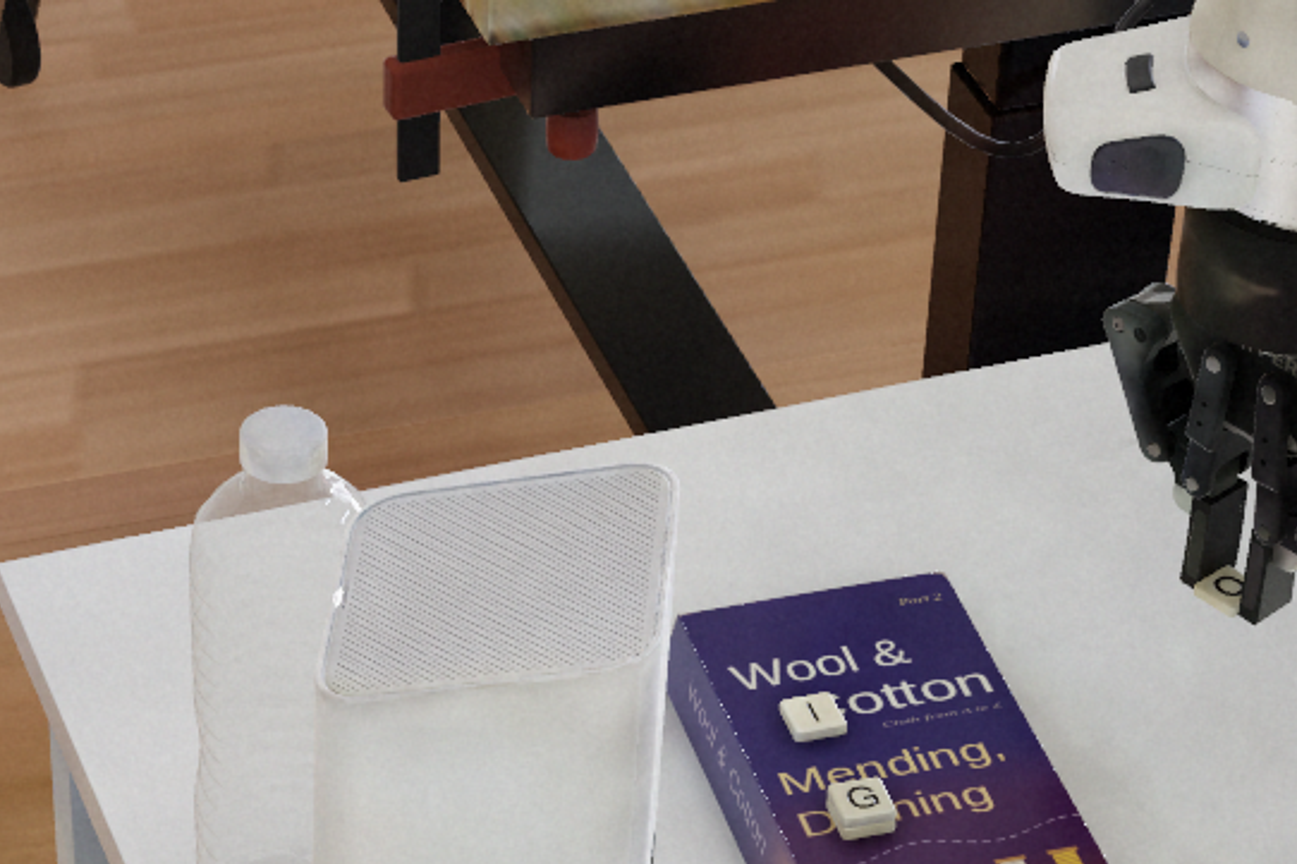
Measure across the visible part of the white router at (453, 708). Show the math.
Physical size ≈ 10.2 cm
Opposite edges: (313, 707), (662, 711)
Size in pixels = √((662 - 313)² + (711 - 707)²) = 349 px
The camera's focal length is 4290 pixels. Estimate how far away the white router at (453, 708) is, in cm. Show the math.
Distance from the camera = focal length · physical size / size in pixels = 4290 · 10.2 / 349 = 125.4 cm
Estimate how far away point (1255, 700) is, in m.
1.574
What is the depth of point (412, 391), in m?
2.767
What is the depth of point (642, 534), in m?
1.287
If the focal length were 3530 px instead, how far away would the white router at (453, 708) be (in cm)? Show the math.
Distance from the camera = focal length · physical size / size in pixels = 3530 · 10.2 / 349 = 103.2 cm
